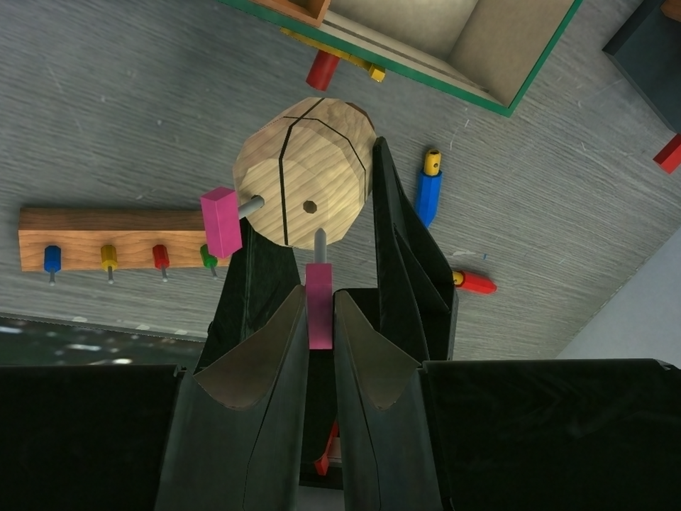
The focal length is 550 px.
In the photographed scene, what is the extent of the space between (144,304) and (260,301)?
229mm

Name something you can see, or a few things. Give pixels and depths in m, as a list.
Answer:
- blue tapered cylinder (425, 209): 0.456 m
- red tapered cylinder (479, 282): 0.549 m

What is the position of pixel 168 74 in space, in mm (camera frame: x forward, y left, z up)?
(331, 104, 109)

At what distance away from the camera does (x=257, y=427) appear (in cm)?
6.9

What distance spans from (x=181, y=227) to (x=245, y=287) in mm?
168

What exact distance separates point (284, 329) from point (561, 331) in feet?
2.204

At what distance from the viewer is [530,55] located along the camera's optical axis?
0.323 metres

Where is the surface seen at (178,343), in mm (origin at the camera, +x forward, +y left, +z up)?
(469, 138, -75)

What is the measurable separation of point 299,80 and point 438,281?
182 mm

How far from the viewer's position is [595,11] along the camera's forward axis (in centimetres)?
41.3

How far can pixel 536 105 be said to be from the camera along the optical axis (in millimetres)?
450

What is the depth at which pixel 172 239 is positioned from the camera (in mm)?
374

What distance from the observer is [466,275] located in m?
0.537

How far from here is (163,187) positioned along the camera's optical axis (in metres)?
0.376

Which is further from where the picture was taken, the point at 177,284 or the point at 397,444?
the point at 177,284

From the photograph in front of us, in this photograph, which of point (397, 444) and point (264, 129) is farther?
point (264, 129)

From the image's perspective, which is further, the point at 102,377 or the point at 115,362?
the point at 115,362

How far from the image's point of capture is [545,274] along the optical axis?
610mm
